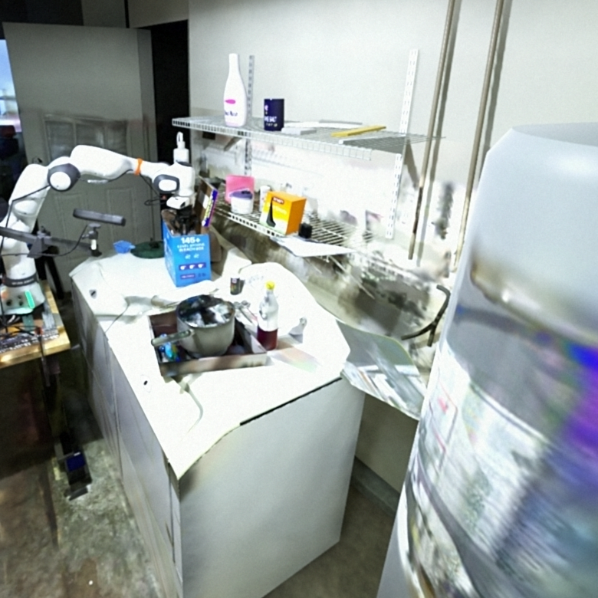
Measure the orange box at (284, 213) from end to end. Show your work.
Real size ≈ 17.6 cm
Edge pixels: (262, 207), (302, 218)
Size in pixels = √((302 - 262)² + (218 - 207)²) = 41 px
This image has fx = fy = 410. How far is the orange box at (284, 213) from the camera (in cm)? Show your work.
Distance from the camera = focal length · real size / size in pixels = 410 · 17.6 / 41 = 176.0 cm
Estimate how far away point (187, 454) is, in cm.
108.7
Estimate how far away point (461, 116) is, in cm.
130.9
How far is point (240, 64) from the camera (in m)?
2.09
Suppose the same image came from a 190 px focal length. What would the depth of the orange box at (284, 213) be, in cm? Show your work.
Distance from the camera = focal length · real size / size in pixels = 190 · 17.6 / 41 = 81.6 cm
